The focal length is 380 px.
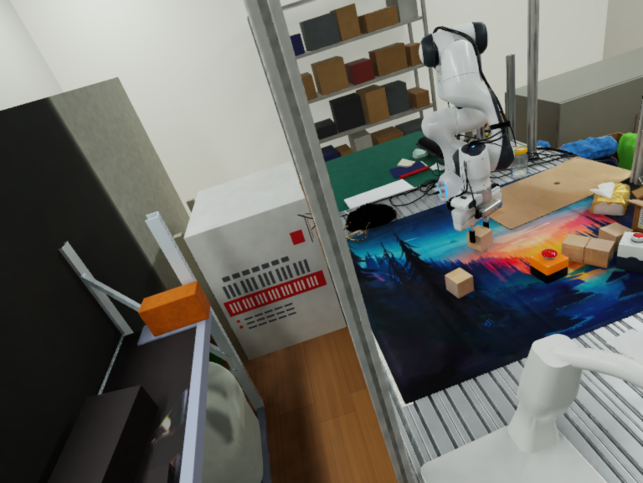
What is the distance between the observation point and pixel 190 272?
5.109 feet

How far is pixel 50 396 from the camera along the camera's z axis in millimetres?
1162

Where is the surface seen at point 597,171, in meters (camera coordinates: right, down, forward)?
(1.115, -0.283, 1.518)

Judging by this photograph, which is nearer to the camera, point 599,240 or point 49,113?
point 599,240

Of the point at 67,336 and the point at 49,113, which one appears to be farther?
the point at 49,113

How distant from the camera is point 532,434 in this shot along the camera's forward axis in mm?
711

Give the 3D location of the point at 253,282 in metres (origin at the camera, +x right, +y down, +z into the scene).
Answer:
(-0.371, 0.221, 2.043)

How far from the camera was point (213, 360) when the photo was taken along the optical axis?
6.205 feet

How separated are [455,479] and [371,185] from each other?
1.604m

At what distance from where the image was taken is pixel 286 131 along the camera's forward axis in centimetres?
38.0

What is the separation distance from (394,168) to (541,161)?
0.765 m

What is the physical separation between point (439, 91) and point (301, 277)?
1.155m

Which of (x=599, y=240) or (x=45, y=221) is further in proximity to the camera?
(x=45, y=221)

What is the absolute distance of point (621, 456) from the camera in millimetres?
700

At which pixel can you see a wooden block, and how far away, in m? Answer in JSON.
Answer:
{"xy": [486, 238], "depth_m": 1.263}

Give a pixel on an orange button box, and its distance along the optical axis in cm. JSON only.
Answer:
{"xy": [541, 267], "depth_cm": 109.6}

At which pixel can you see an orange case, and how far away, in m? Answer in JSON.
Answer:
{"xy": [187, 303], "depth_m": 1.472}

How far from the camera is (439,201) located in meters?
1.687

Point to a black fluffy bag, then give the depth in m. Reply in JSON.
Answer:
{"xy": [385, 214], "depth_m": 1.618}

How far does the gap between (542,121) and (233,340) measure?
2550mm

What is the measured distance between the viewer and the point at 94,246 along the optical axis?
1.657 metres
